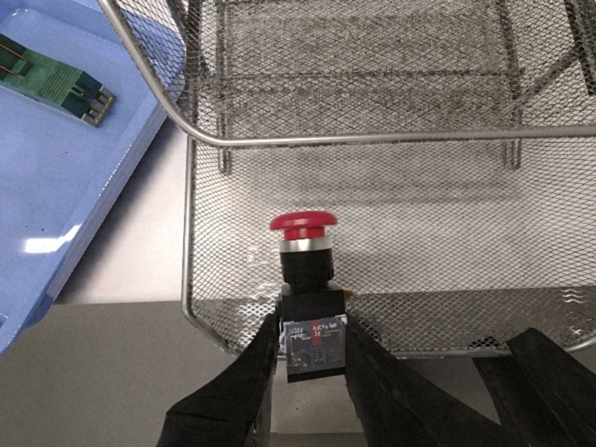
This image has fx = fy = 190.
Question: How far ahead along the tool axis is the silver mesh rack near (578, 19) from the TCP?
A: 0.032 metres B: 0.020 metres C: 0.053 metres D: 0.086 metres
Answer: C

Question: Tell me the sideways distance I'd have to cover to line up with the silver mesh rack.
A: 0.184 metres to the right B: 0.184 metres to the left
Answer: A

